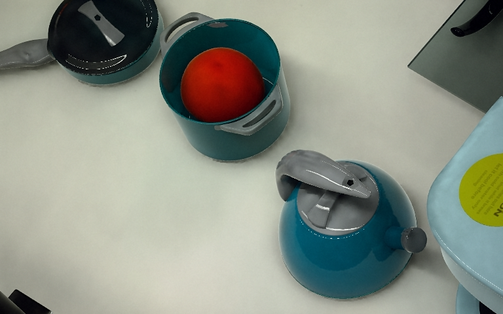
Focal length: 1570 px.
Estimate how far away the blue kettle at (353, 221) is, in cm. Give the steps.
Real span ≈ 12.3 cm
Edges: (278, 226), (416, 218)
Span in pixels = √((416 − 278)² + (226 − 218)²) = 138 px
Distance = focal length × real span ÷ span in pixels = 1570 × 12.3 ÷ 138 = 139.9 cm
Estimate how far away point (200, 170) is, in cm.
149.6
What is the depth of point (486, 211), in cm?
118.3
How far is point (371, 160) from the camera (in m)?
1.465
